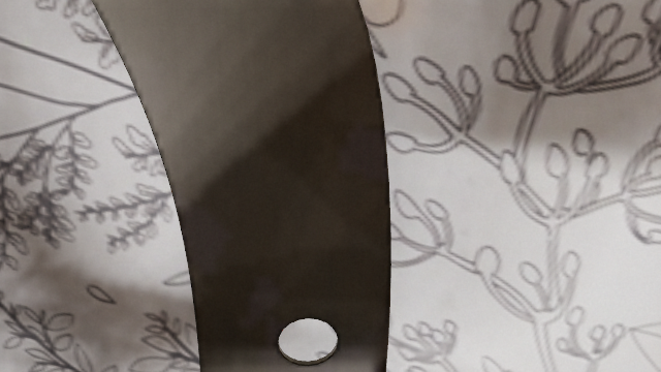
Comparing how far the surface at x=186, y=80 and the surface at x=627, y=304 are from the camera, the nearer is the surface at x=186, y=80.
As far as I can tell, the surface at x=202, y=22 is 6.8 centimetres from the camera.
The scene depth at the surface at x=405, y=333 is 14.2 centimetres.
The actual distance between the surface at x=414, y=343 and the surface at x=202, y=22 is close to 9.0 centimetres.
Measured from the camera, the surface at x=414, y=343 is 14.3 centimetres away.
From the viewpoint of this photo, the surface at x=219, y=169 is 7.6 centimetres away.
The scene depth at the surface at x=497, y=152 is 12.4 centimetres.
